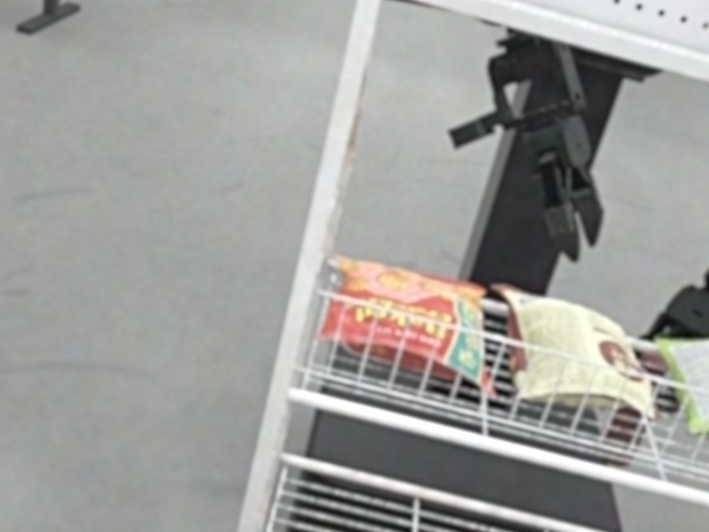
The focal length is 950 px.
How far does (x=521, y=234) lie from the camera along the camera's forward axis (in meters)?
1.692

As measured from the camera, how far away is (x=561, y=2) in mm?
651

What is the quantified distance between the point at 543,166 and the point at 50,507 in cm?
120.4

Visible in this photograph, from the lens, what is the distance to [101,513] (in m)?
1.836

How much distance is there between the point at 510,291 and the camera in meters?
0.998

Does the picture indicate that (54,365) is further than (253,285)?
No

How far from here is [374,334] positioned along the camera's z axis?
82.7 cm

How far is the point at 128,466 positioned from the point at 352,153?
48.54 inches

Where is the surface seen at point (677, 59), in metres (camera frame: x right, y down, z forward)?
(0.221, -0.141, 0.645)

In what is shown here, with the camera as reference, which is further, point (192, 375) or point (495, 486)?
point (192, 375)

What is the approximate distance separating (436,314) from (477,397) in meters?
1.014

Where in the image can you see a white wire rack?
(581, 22)

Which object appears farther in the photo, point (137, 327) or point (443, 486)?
point (137, 327)

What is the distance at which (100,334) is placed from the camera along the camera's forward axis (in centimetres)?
238.2

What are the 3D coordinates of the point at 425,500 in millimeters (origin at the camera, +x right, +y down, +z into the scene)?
(120, 395, 1598)

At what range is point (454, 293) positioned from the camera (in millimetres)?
955

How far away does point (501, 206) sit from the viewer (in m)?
1.674

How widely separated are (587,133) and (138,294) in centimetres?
142.5
